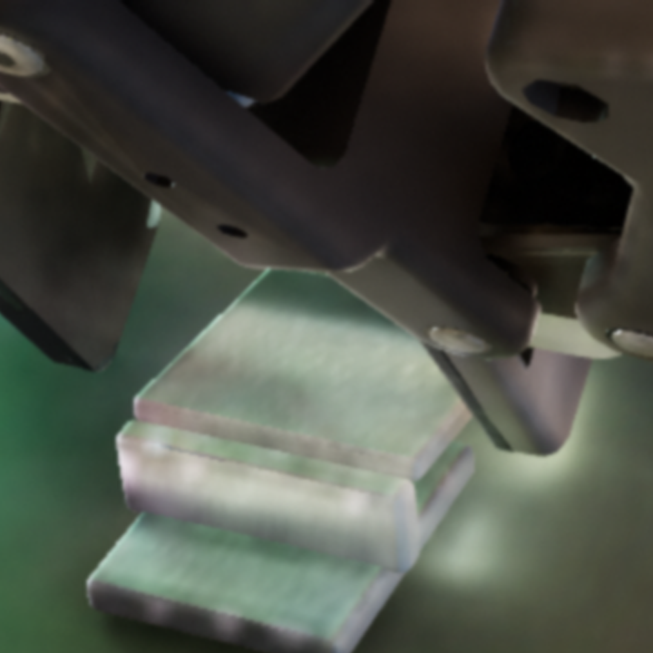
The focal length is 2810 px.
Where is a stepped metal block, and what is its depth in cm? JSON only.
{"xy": [322, 406], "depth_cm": 28.1}
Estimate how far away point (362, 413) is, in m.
0.279
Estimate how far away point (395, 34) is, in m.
0.215
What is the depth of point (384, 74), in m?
0.214
